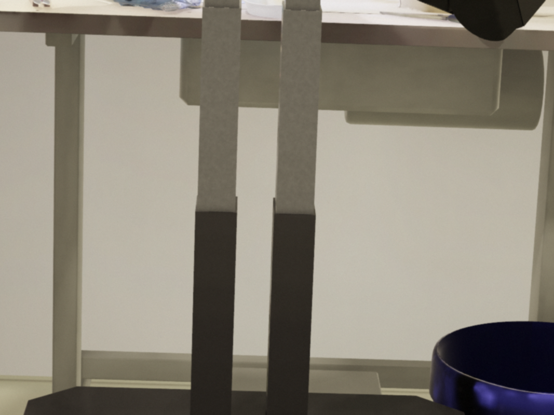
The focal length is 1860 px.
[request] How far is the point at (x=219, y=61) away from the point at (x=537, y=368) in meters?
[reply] About 0.99m apart.
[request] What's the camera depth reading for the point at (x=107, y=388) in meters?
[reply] Estimated at 2.62m.
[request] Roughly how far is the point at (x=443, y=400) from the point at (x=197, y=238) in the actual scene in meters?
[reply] 0.64m
